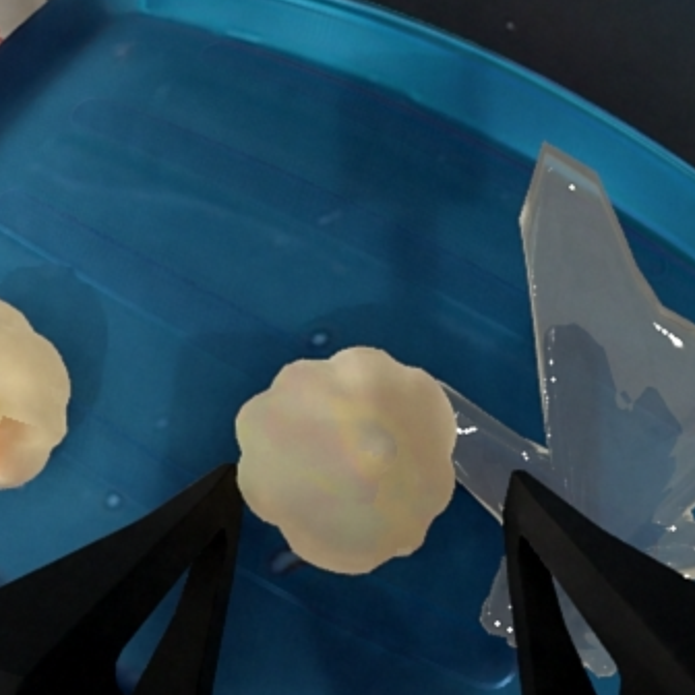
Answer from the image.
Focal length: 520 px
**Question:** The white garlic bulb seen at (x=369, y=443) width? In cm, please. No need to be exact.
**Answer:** approx. 4 centimetres

